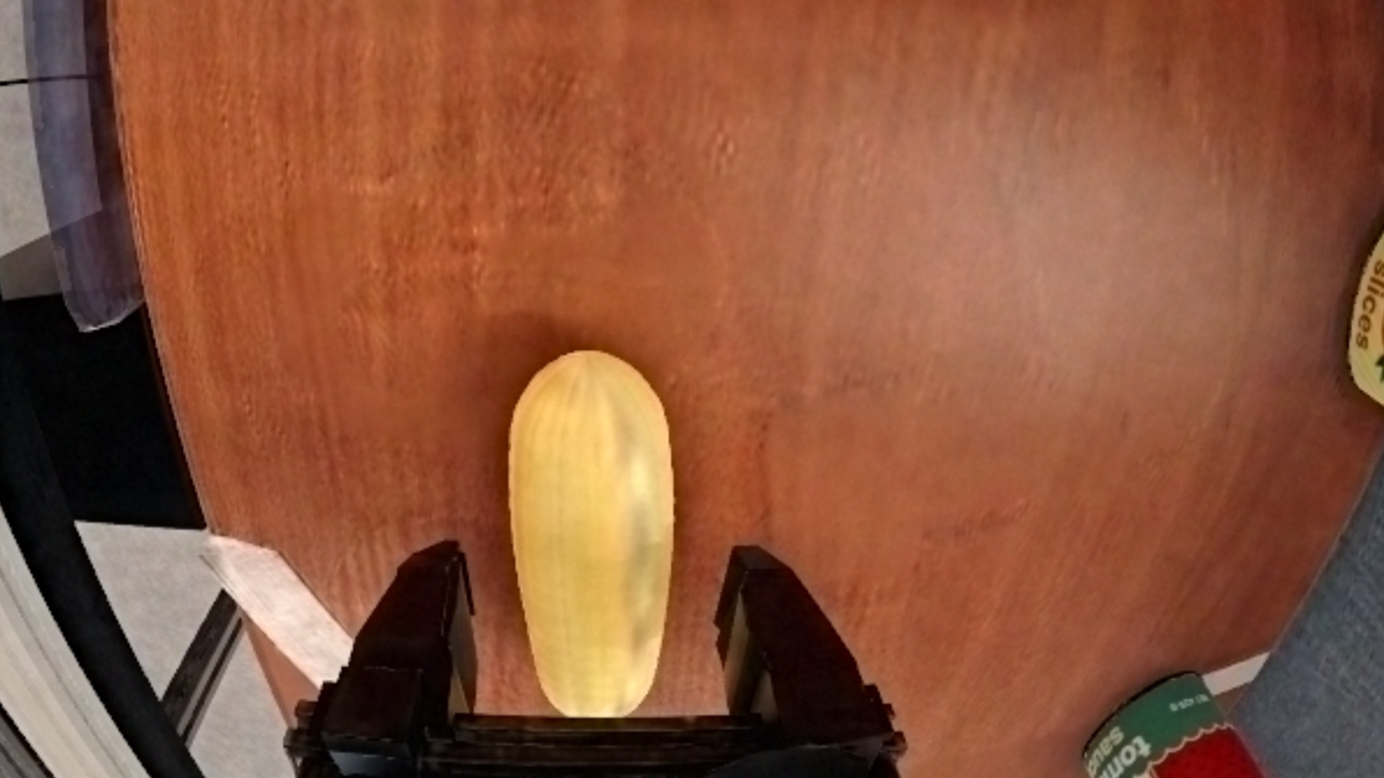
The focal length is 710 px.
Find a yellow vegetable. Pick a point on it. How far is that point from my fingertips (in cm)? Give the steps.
Where the fingertips would meet: pixel (598, 570), depth ≈ 14.1 cm
Yellow vegetable: pixel (588, 667), depth ≈ 13.7 cm
Forward = object depth - fingertip depth = 13.7 - 14.1 = -0.4 cm
Right of the fingertips ≈ -0.2 cm
Down from the fingertips ≈ 1.9 cm
Distance = √(forward² + right² + down²) = √((-0.4)² + (-0.2)² + 1.9²) = 2.0 cm
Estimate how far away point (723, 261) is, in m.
0.128
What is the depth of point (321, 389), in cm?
13.9
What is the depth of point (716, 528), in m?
0.158
